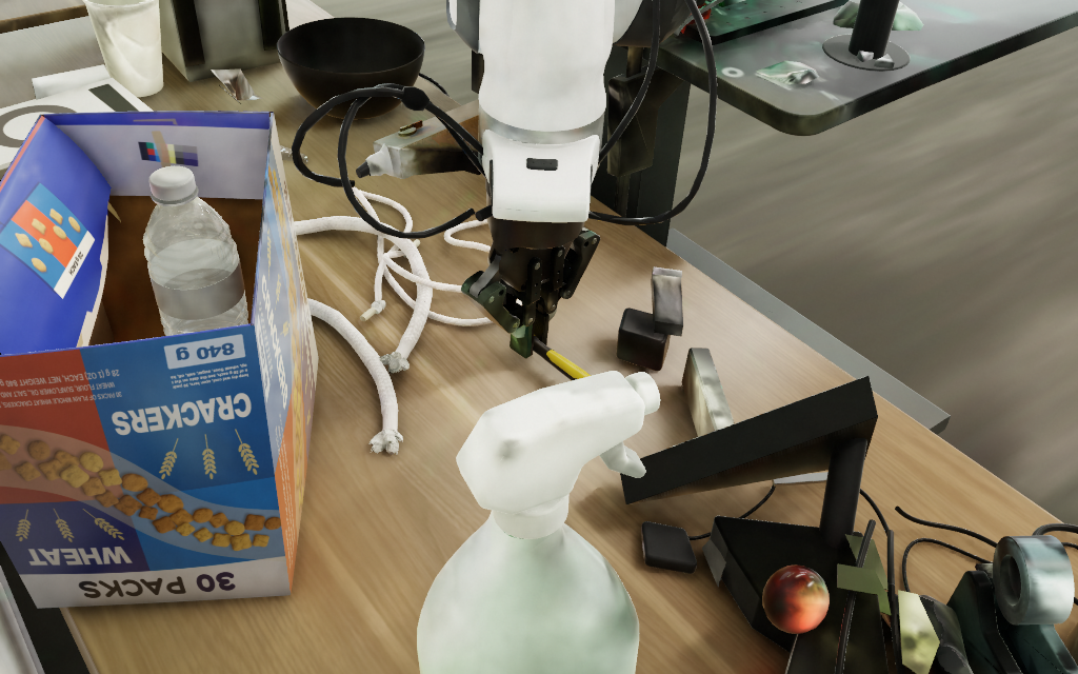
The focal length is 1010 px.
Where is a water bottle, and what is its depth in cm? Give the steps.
Pixel: (185, 297)
Edge pixels: (149, 274), (238, 257)
Size in the image = √((238 − 149)² + (274 − 257)²) = 91 px
Physical size ≈ 6.1 cm
Depth = focal length × physical size ÷ size in the image = 1010 × 6.1 ÷ 91 = 67.7 cm
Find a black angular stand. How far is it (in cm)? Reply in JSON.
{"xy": [814, 434], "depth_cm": 66.5}
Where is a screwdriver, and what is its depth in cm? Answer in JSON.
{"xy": [558, 363], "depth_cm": 81.9}
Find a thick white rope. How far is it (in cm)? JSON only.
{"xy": [363, 347], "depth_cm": 84.2}
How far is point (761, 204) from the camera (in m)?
2.22
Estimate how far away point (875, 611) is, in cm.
63.3
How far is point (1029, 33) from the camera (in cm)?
101.6
